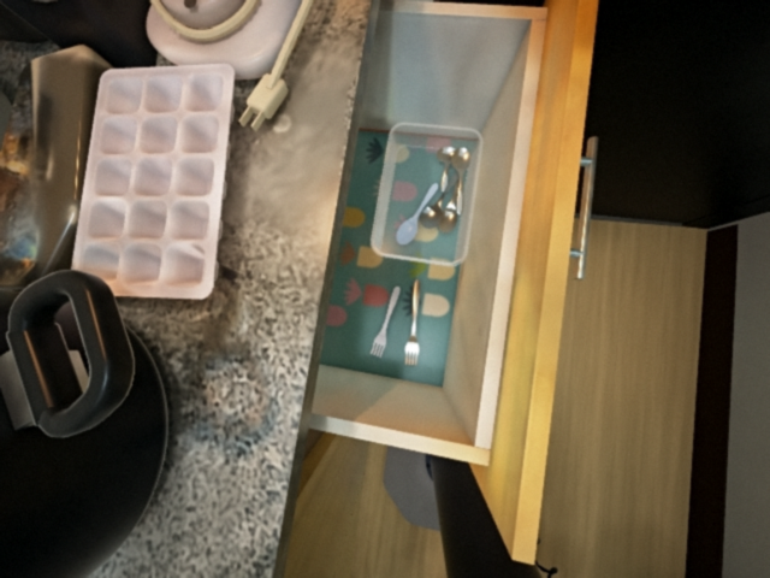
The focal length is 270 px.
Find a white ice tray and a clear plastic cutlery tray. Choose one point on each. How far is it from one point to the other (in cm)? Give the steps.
White ice tray: at (129, 228), depth ≈ 20.9 cm
Clear plastic cutlery tray: at (398, 181), depth ≈ 57.9 cm
Offset in the image plane ≈ 29.8 cm
Depth offset = 57.9 - 20.9 = 37.0 cm
Distance = sqrt(offset in the image plane^2 + depth offset^2) = sqrt(29.8^2 + 37.0^2) = 47.5 cm
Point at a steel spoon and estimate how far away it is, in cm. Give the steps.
Location: (449, 223)
Edges: (445, 233), (459, 181)
Apparent size = sqrt((459 - 445)^2 + (233 - 181)^2) = 54 px
Physical size ≈ 11.4 cm
Depth = focal length * physical size / apparent size = 270 * 11.4 / 54 = 57.0 cm
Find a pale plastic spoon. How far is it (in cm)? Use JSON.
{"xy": [410, 226], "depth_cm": 56.4}
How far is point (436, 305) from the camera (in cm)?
55.1
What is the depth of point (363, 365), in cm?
55.3
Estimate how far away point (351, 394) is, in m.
0.407
